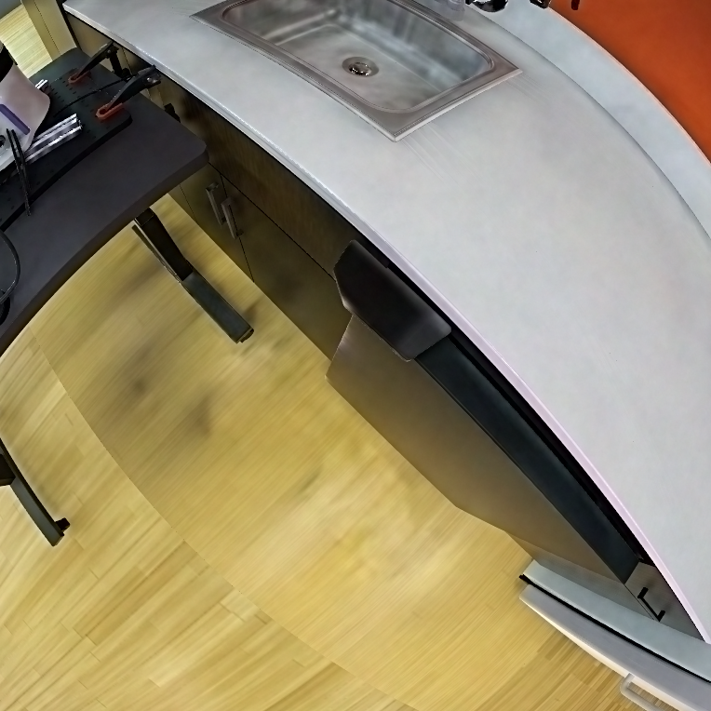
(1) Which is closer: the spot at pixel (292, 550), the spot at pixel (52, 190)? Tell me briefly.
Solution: the spot at pixel (52, 190)
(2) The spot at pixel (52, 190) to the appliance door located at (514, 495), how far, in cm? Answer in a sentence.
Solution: I'd say 81.1 centimeters.
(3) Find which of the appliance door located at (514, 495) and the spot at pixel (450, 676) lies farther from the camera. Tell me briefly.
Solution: Probably the spot at pixel (450, 676).
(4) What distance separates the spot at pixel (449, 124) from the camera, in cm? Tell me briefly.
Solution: Close to 41.8 centimeters.
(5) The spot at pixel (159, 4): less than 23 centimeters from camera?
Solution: no
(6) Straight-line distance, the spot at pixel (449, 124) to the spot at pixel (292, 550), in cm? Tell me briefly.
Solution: Just about 120.0 centimeters.
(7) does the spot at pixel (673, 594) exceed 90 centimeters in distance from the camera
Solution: no
